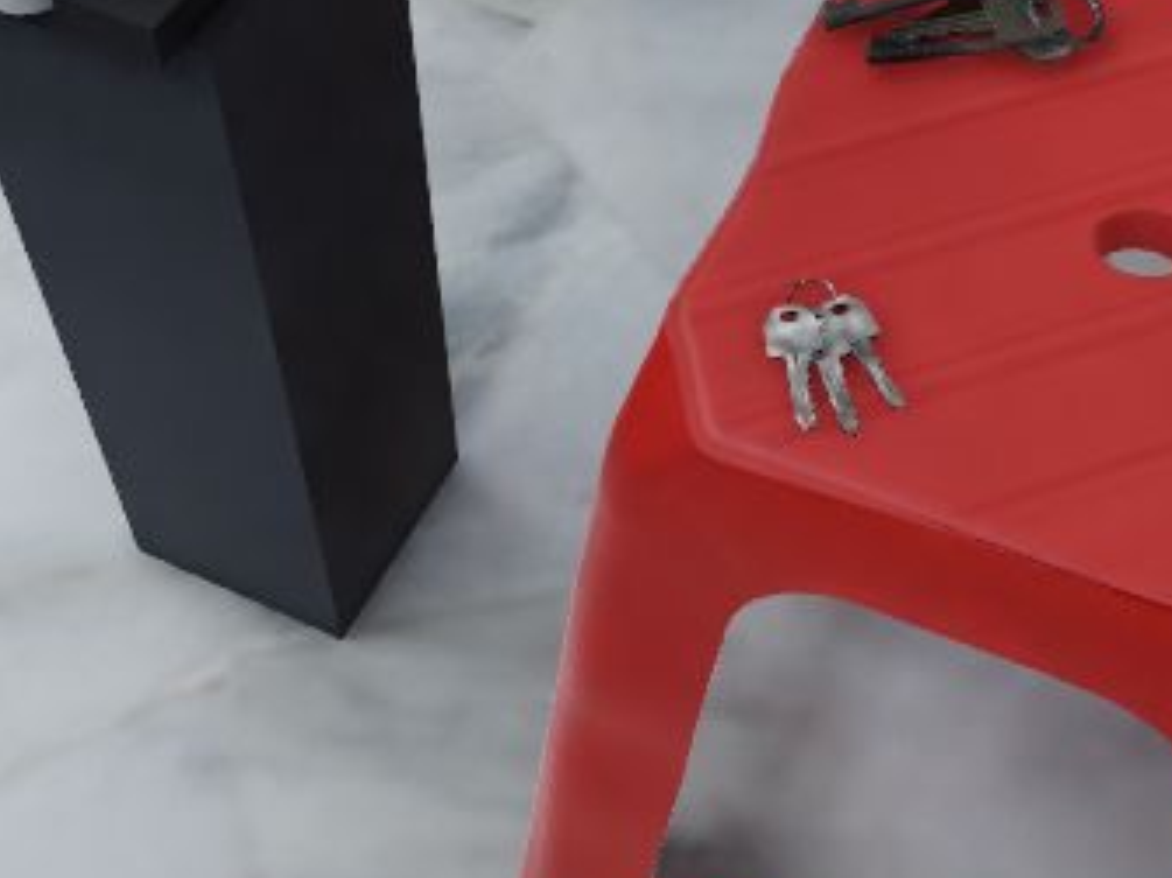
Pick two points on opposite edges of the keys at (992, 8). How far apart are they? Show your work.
Physical span ~ 10.0 cm
Endpoints: (826, 12), (1101, 7)
Span in pixels = sqrt((1101 - 826)**2 + (12 - 7)**2) = 275 px
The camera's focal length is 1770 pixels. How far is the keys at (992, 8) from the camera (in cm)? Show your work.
Distance from the camera = focal length * physical span / span in pixels = 1770 * 10.0 / 275 = 64.4 cm
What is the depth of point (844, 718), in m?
0.972
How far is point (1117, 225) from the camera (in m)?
0.603
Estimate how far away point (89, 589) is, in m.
1.033
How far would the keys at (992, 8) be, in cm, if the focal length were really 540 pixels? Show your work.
Distance from the camera = focal length * physical span / span in pixels = 540 * 10.0 / 275 = 19.6 cm
